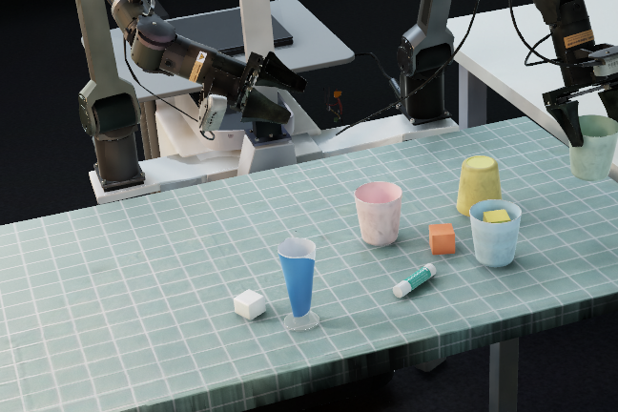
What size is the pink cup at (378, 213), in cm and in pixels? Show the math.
Physical span ≈ 10.4 cm
Edge pixels: (378, 181), (378, 245)
Span in pixels = 245 − 181 = 64 px
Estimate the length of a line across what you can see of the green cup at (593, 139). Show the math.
Physical span ≈ 10.4 cm
Edge pixels: (584, 180), (600, 115)
Span in pixels = √((600 − 584)² + (180 − 115)²) = 67 px
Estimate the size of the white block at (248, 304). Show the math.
Physical span ≈ 4.8 cm
Edge pixels: (236, 313), (263, 295)
Span in pixels = √((263 − 236)² + (313 − 295)²) = 32 px
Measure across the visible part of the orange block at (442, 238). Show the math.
Physical span ≈ 4.7 cm
Edge pixels: (442, 224), (442, 254)
Span in pixels = 254 − 224 = 30 px
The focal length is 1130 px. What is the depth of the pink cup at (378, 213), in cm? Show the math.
Depth = focal length × physical span / span in pixels = 1130 × 10.4 / 64 = 183.6 cm
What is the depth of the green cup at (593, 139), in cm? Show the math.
Depth = focal length × physical span / span in pixels = 1130 × 10.4 / 67 = 175.4 cm
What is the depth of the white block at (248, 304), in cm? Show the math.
Depth = focal length × physical span / span in pixels = 1130 × 4.8 / 32 = 169.5 cm
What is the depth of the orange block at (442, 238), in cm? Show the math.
Depth = focal length × physical span / span in pixels = 1130 × 4.7 / 30 = 177.0 cm
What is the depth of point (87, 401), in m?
1.48
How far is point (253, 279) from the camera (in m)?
1.72
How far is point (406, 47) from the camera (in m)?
2.05
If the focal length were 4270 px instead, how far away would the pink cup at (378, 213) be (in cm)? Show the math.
Depth = focal length × physical span / span in pixels = 4270 × 10.4 / 64 = 693.9 cm
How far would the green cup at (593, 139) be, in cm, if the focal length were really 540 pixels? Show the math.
Depth = focal length × physical span / span in pixels = 540 × 10.4 / 67 = 83.8 cm
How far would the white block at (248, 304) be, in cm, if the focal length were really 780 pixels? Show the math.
Depth = focal length × physical span / span in pixels = 780 × 4.8 / 32 = 117.0 cm
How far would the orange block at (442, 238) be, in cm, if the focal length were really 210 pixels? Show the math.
Depth = focal length × physical span / span in pixels = 210 × 4.7 / 30 = 32.9 cm
